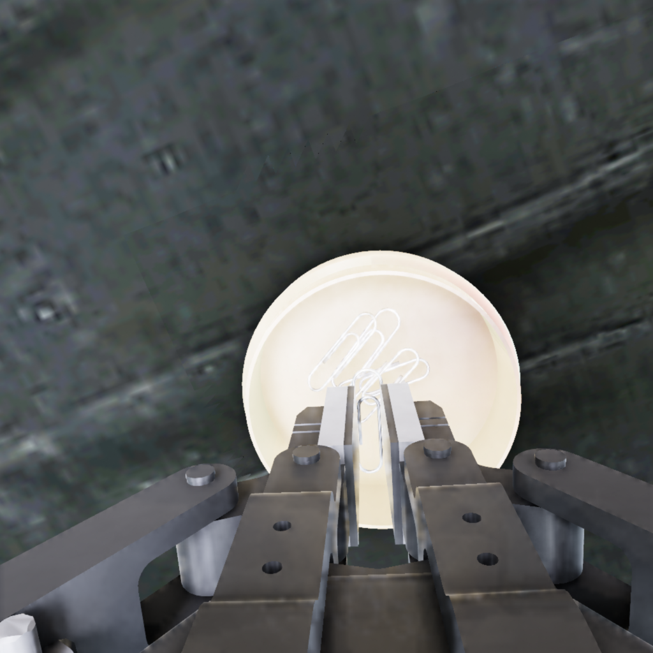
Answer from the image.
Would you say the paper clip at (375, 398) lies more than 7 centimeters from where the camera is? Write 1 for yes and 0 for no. 1
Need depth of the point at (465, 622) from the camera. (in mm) 61
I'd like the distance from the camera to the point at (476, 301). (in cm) 16.6
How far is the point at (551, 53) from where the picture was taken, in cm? 16.4
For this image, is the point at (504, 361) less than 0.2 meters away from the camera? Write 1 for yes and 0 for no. 1
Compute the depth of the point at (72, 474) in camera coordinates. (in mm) 200
